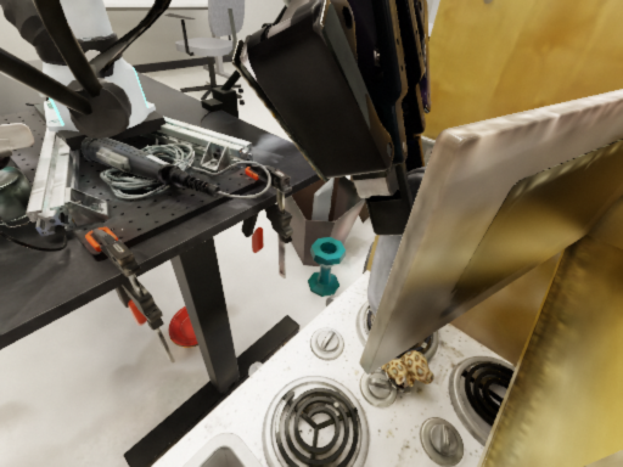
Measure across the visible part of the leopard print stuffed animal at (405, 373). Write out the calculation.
Real size ≈ 5.1 cm
Endpoints: (393, 380), (426, 363)
Size in the image = √((426 - 393)² + (380 - 363)²) = 37 px
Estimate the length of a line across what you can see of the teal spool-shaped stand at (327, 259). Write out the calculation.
Real size ≈ 24.9 cm
Endpoints: (324, 296), (329, 237)
Size in the image = √((329 - 324)² + (296 - 237)²) = 59 px
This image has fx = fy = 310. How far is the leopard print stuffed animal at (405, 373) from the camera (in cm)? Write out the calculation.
Depth = focal length × real size / size in the image = 310 × 5.1 / 37 = 42.7 cm
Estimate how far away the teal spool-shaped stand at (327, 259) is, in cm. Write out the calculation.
Depth = focal length × real size / size in the image = 310 × 24.9 / 59 = 130.8 cm
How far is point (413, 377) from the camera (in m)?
0.420
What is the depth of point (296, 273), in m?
1.350
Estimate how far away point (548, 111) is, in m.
0.121
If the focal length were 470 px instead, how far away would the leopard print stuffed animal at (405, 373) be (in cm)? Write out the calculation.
Depth = focal length × real size / size in the image = 470 × 5.1 / 37 = 64.8 cm
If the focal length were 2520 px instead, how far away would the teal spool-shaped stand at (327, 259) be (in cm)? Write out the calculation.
Depth = focal length × real size / size in the image = 2520 × 24.9 / 59 = 1063.5 cm
